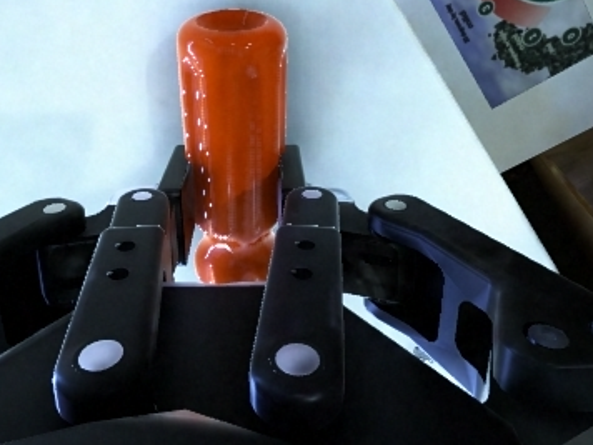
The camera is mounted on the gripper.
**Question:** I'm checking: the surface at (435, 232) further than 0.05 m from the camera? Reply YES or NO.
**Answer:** YES.

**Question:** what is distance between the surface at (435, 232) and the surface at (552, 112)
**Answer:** 0.293 m.

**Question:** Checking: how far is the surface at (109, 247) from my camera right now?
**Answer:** 0.094 m.

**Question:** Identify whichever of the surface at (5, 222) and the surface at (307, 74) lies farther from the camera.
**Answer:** The surface at (307, 74).

